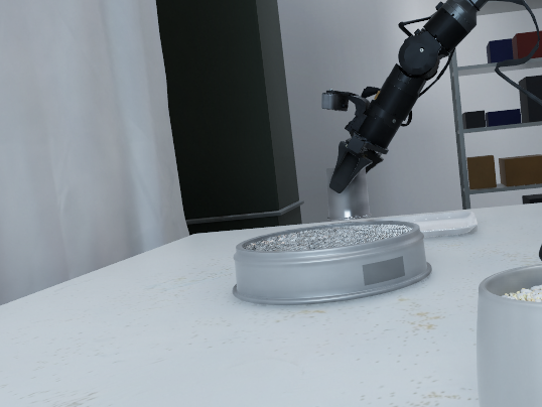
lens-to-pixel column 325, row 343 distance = 44.8 centimeters
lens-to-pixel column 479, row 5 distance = 86.9 centimeters
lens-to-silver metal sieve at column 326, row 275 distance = 56.4 centimeters
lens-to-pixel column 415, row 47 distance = 89.1 centimeters
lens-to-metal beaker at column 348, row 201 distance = 94.8 centimeters
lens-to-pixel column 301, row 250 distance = 57.3 centimeters
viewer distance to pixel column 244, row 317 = 55.6 centimeters
